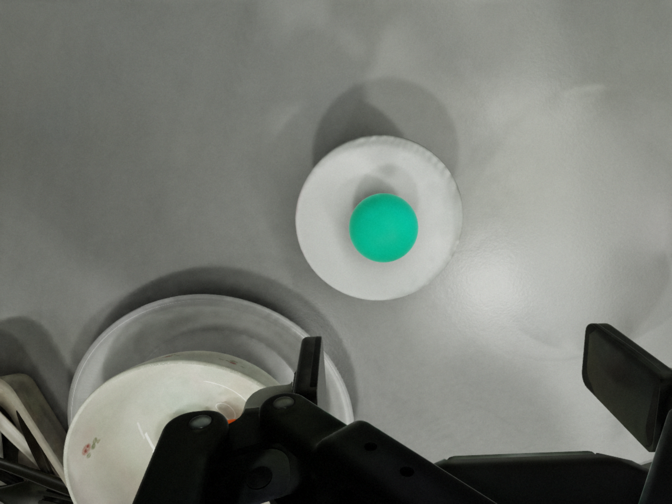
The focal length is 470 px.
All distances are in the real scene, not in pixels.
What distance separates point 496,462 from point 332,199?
21.3 centimetres

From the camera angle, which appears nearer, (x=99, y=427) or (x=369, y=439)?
(x=369, y=439)

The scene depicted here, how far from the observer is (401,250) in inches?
10.21

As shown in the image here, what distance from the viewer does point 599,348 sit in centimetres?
14.6

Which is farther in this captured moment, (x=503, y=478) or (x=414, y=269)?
(x=414, y=269)

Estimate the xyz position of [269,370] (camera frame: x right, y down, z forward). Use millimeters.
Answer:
(-55, 98, 390)

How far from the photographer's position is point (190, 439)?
10.0 cm

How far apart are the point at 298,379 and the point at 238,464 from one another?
0.092ft

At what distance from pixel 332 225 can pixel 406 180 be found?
0.053 metres

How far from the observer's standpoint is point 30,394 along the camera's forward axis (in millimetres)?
377

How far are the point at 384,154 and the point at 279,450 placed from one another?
0.207 m

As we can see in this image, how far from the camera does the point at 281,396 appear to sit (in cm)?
11.4

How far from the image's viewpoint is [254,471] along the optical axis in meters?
0.107

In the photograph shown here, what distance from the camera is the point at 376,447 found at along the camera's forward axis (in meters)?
0.089

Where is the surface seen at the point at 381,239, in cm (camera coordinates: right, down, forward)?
(2.4, -0.7, 25.3)

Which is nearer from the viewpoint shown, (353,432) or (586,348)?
(353,432)

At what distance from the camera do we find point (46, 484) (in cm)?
39.8
